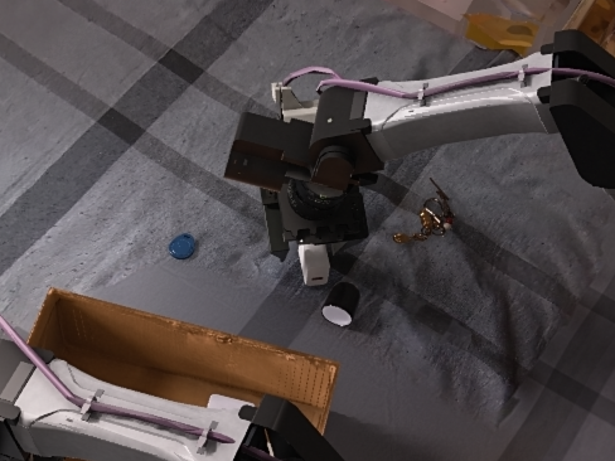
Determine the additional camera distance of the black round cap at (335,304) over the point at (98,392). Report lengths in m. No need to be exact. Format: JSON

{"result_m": 0.5}

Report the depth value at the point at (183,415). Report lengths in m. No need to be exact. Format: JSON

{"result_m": 1.0}

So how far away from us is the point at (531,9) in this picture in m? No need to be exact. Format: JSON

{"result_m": 2.1}

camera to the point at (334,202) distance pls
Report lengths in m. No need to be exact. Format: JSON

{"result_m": 1.4}

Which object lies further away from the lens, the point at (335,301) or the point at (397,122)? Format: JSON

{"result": "point at (335,301)"}

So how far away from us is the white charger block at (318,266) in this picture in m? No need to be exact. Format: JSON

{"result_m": 1.5}

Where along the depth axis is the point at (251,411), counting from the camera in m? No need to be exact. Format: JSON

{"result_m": 1.0}

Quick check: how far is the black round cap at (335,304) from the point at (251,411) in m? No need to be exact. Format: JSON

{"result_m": 0.5}

